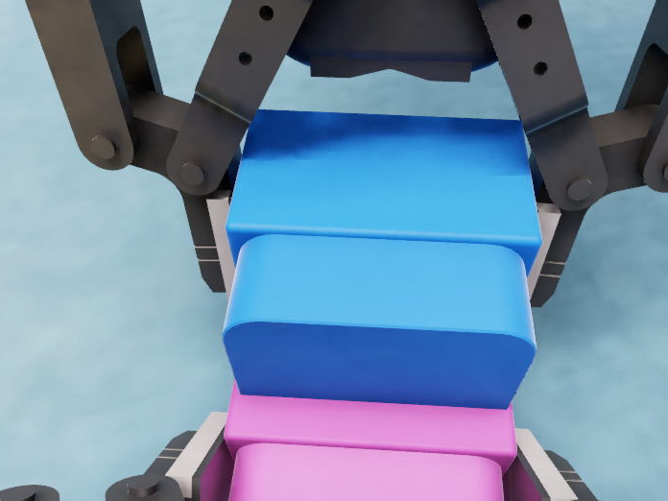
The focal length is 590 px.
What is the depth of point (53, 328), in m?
0.20
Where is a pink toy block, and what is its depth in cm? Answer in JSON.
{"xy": [387, 474], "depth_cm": 12.3}
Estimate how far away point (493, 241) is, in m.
0.12
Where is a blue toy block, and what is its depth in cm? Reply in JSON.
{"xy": [338, 226], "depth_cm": 11.7}
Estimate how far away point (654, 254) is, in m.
0.22
